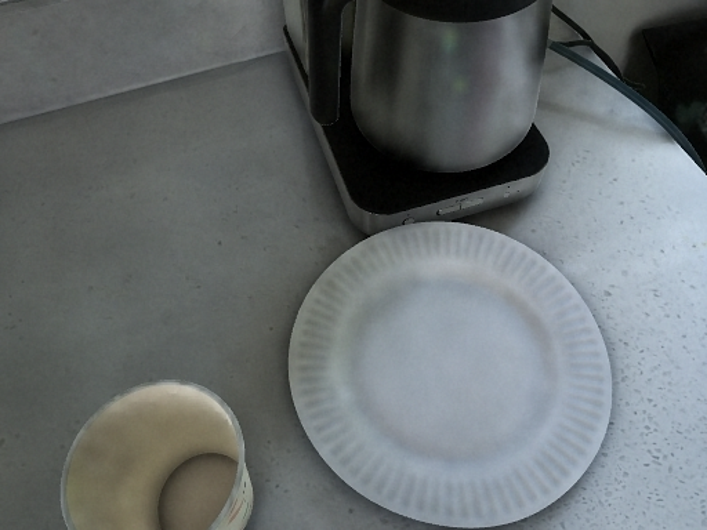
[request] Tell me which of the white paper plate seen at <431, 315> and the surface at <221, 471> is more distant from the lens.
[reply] white paper plate seen at <431, 315>
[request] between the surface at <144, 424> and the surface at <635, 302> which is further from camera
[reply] surface at <635, 302>
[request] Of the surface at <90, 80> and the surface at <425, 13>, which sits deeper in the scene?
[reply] surface at <90, 80>
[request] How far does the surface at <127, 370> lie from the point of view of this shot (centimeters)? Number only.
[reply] 42.1
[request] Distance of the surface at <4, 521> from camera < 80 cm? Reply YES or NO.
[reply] YES.
